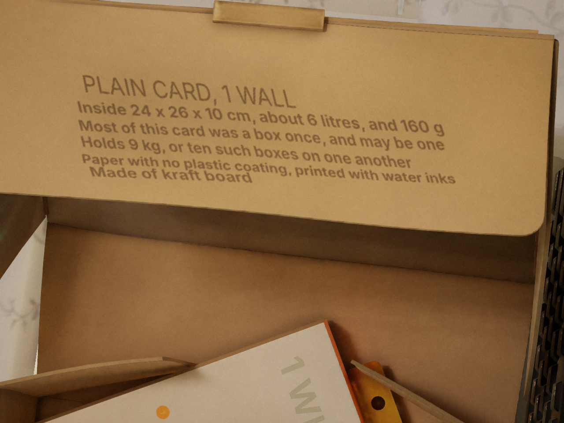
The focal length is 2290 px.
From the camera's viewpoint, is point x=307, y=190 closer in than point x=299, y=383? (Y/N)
Y.

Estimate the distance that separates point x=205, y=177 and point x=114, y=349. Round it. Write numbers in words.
Twenty-eight centimetres.

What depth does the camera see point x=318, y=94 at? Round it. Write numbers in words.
One hundred eight centimetres.

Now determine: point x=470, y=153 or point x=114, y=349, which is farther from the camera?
Point x=114, y=349.

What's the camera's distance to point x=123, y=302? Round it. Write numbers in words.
One hundred thirty-one centimetres.

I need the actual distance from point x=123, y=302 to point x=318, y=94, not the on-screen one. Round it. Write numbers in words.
Twenty-eight centimetres.

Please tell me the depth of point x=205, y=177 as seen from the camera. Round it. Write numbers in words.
One hundred seven centimetres.

